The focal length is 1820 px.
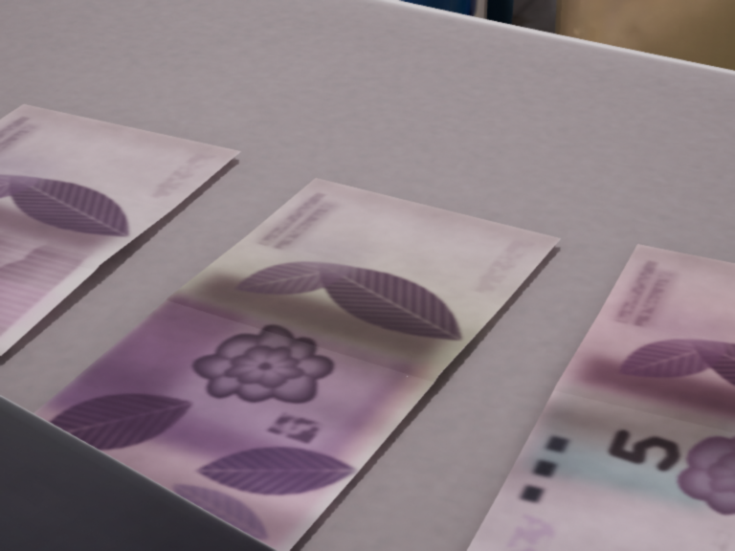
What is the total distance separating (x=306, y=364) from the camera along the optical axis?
36.3cm

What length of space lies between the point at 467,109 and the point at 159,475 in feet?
0.59

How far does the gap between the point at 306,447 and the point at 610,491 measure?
57 mm

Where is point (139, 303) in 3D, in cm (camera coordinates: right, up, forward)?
(-4.9, -0.6, 38.6)

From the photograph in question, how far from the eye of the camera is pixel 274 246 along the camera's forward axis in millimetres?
406

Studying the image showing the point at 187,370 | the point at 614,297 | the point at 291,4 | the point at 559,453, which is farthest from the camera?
the point at 291,4

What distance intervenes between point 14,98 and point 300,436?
0.573 feet

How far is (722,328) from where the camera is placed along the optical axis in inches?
14.95

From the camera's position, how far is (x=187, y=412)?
34.8cm

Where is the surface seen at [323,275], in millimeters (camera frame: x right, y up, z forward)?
(-9, 0, 395)

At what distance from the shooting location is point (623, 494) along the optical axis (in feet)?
1.08

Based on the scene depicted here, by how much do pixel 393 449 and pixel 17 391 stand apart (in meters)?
0.08

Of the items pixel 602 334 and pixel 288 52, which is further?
pixel 288 52

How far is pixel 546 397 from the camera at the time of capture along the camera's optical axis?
14.12 inches

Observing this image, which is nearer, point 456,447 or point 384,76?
point 456,447

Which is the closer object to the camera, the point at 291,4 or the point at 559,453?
the point at 559,453

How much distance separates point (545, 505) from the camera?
325 mm

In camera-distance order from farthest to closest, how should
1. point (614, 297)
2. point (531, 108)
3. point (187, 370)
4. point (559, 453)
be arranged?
point (531, 108) → point (614, 297) → point (187, 370) → point (559, 453)

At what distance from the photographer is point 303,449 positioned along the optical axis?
338mm

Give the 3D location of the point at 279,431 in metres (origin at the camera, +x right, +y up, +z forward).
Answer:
(-0.017, -0.030, 0.343)

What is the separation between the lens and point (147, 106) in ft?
1.55

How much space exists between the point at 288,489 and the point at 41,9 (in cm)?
24.9

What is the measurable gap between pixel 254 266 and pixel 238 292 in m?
0.01
